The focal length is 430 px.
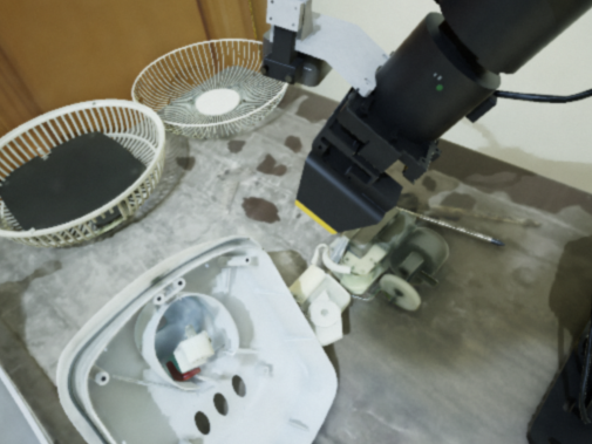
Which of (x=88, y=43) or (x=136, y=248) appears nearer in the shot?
(x=136, y=248)

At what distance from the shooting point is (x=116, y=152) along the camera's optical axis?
593 millimetres

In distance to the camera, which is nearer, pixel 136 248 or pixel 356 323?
pixel 356 323

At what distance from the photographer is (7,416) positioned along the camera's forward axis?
1.275ft

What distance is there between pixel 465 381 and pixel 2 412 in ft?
1.354

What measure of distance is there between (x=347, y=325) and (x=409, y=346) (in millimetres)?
60

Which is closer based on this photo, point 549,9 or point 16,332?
point 549,9

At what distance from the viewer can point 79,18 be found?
0.620m

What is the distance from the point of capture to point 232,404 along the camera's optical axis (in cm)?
34.1

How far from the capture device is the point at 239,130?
24.02 inches

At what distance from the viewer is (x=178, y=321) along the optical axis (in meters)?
0.394

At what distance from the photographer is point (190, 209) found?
1.778 ft

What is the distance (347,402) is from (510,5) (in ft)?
1.017

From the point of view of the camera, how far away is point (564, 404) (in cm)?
35.0

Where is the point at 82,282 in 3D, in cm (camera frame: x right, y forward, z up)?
(-23.8, 48.3, -6.8)

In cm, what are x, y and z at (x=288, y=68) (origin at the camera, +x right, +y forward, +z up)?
(-0.4, 25.9, 9.2)

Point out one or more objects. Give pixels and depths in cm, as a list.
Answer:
- fan motor assembly (354,252): 41.4 cm
- cream wire fan guard (231,100): 68.6 cm
- white plastic fan housing (169,341): 36.3 cm

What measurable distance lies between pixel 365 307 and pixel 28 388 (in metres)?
0.328
